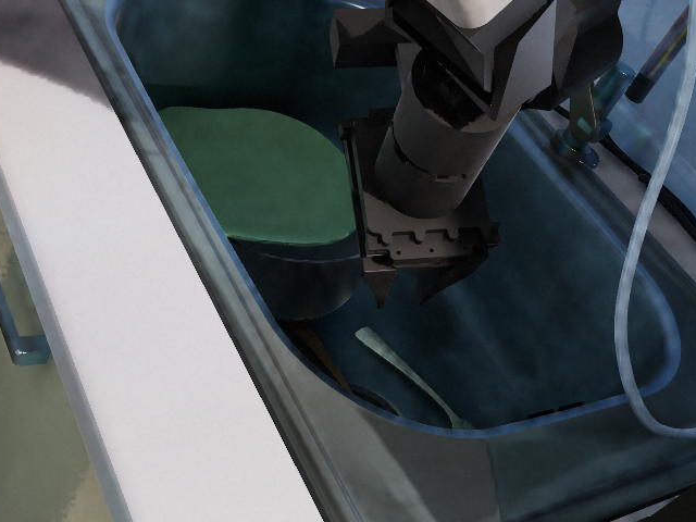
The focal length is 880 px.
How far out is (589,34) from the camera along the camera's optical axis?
450 mm

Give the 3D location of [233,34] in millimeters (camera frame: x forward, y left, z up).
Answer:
(810, 106, 210)

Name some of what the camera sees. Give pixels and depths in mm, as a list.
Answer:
- tap lever [586, 112]: 757 mm
- spoon [306, 333]: 748 mm
- hose [668, 152]: 434 mm

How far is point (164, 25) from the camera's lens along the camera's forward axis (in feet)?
2.50

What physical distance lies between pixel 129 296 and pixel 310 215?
0.30 meters

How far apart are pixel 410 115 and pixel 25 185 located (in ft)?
0.73

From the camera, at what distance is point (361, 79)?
89.1cm

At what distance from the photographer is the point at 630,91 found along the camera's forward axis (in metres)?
0.75

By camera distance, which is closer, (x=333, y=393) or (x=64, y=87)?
(x=333, y=393)

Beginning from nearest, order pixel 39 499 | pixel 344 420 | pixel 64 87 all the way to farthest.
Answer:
1. pixel 344 420
2. pixel 39 499
3. pixel 64 87

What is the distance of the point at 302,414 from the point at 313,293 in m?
0.26

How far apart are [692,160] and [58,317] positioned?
1.924 feet

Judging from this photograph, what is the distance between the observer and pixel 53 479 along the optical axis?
48.5cm

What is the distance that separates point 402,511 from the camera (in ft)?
1.42

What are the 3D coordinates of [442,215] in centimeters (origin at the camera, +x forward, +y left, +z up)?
(51.8, -5.5, 2.7)

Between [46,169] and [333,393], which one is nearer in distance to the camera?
[333,393]

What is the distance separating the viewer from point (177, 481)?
0.40 meters

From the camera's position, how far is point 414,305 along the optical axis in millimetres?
840
